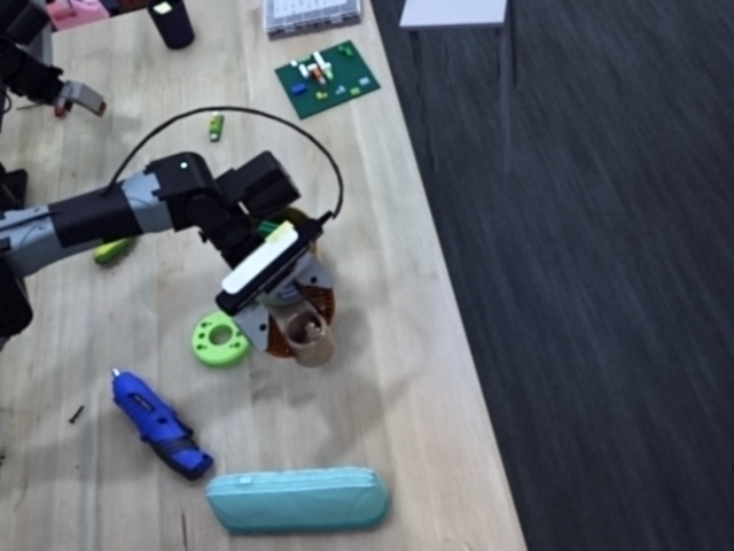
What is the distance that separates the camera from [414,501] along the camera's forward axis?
1055 millimetres

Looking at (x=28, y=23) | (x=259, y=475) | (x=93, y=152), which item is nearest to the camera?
(x=259, y=475)

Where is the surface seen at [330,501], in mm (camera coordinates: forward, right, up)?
(1003, -43, -268)

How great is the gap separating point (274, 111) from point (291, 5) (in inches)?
10.68

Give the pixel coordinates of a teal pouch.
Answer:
(338, 488)

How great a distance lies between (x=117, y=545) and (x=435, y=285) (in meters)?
0.561

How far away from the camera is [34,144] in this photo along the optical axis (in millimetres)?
1600

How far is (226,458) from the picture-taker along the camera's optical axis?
113.5cm

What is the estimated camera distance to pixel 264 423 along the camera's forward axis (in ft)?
3.797

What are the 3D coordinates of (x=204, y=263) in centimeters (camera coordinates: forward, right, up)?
(134.8, -25.9, 1.9)

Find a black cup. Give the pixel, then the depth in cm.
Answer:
(177,20), 164.3 cm

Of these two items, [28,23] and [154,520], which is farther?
[28,23]

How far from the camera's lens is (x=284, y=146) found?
147.8 centimetres

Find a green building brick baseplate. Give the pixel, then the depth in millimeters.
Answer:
(335, 74), 1565 millimeters

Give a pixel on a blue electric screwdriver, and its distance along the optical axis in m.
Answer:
[145,411], 1.151 m

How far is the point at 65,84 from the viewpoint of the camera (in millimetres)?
1383

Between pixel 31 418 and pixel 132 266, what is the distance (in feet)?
0.934

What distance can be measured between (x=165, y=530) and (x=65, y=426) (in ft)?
0.784

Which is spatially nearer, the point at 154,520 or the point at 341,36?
the point at 154,520

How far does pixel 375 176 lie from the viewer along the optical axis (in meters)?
1.398

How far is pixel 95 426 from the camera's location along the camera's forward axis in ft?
3.940
